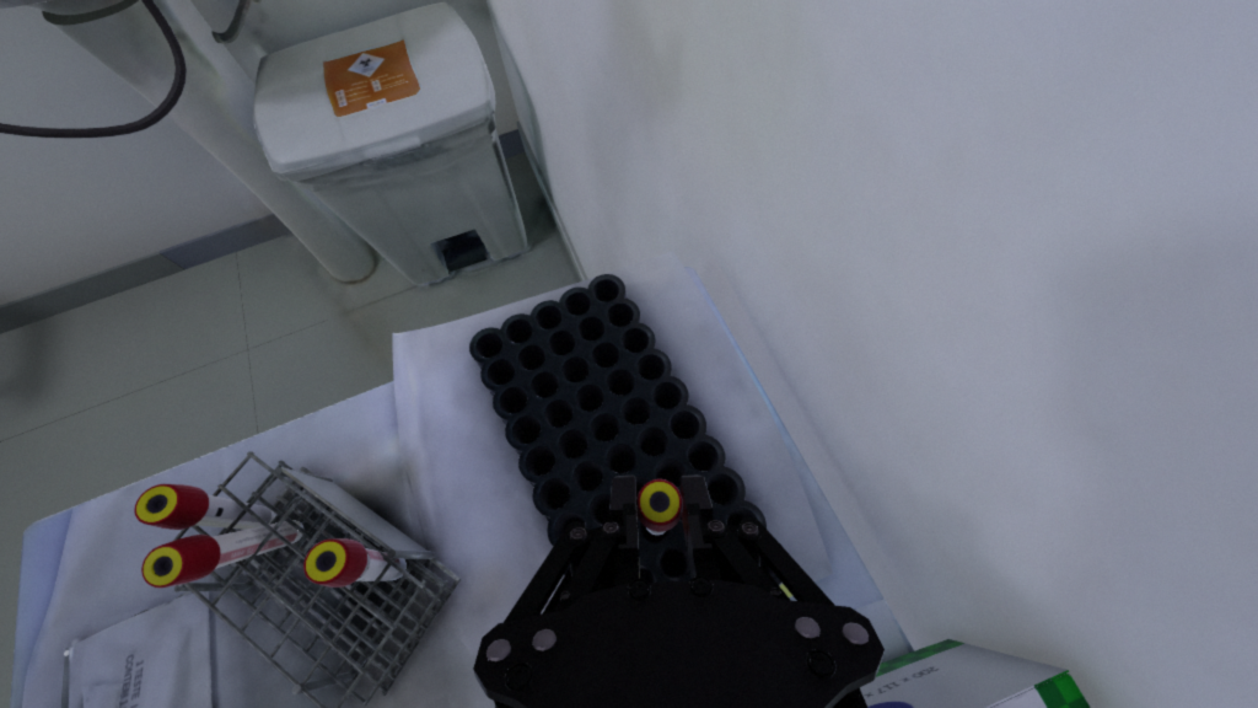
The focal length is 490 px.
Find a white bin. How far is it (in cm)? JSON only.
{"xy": [399, 160], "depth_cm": 84.9}
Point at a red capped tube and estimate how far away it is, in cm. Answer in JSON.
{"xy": [665, 500], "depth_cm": 16.4}
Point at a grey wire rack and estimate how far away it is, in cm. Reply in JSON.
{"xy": [376, 536], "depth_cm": 21.7}
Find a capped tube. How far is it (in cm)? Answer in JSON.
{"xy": [232, 551], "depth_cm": 20.1}
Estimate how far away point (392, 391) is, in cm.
28.8
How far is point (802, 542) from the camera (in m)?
0.25
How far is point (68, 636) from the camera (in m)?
0.24
